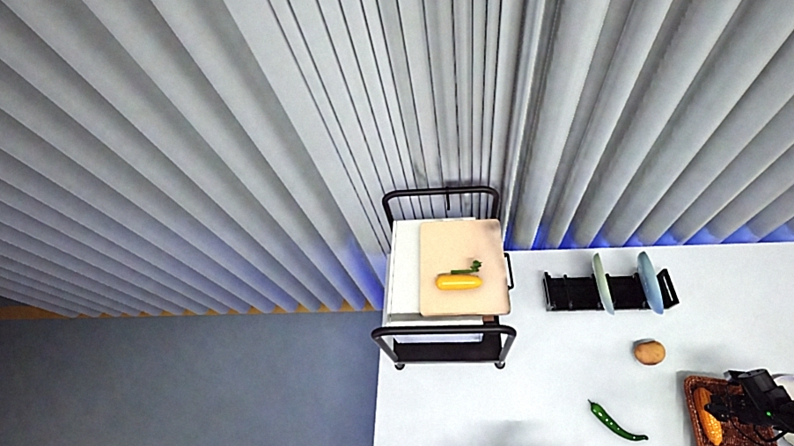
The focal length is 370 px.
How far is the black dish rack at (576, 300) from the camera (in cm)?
126.2
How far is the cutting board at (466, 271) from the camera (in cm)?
106.3
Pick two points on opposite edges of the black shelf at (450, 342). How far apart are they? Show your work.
Real size ≈ 33.0 cm
Edge pixels: (375, 343), (513, 342)
Size in pixels = √((513 − 375)² + (343 − 342)²) = 138 px
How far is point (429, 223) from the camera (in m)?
1.107
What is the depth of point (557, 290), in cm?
128.2
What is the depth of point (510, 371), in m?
1.169
